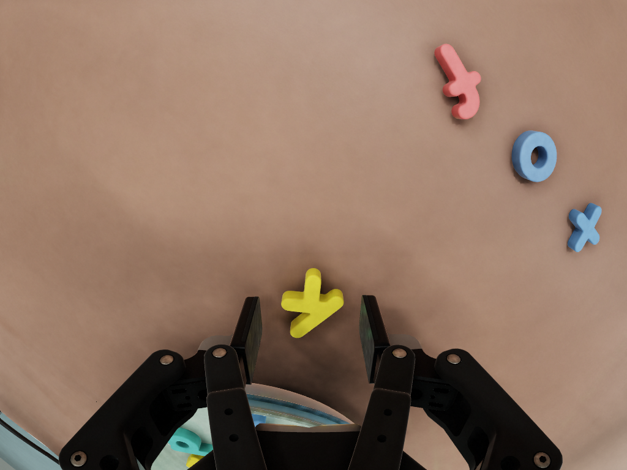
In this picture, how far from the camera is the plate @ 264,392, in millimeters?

156 millimeters

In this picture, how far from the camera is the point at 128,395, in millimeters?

80 millimeters

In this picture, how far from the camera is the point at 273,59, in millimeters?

124 millimeters

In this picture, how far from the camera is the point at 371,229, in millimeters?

152 millimeters

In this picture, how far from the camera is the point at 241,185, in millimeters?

144 millimeters

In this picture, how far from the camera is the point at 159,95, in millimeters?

128 millimeters

